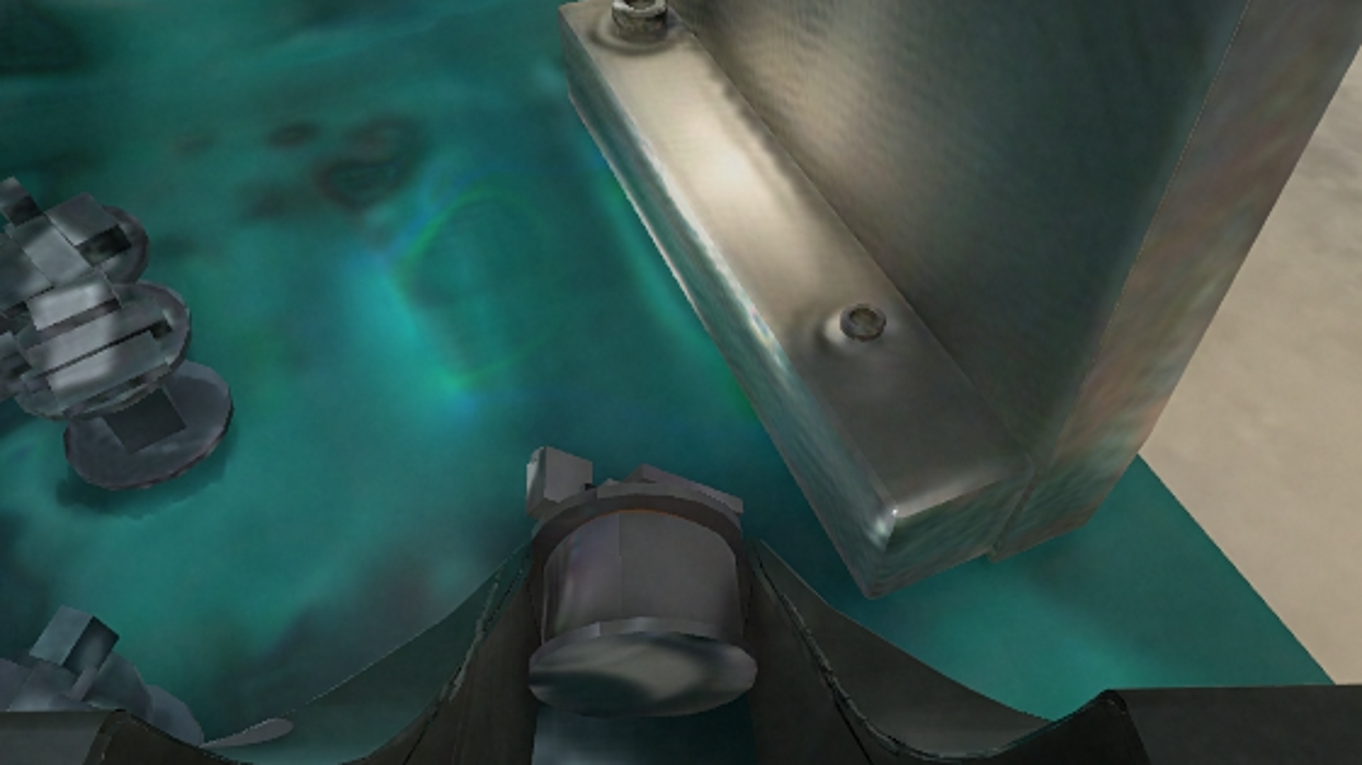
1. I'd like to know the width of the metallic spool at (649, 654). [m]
0.028
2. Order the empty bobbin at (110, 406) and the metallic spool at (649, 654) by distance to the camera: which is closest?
metallic spool
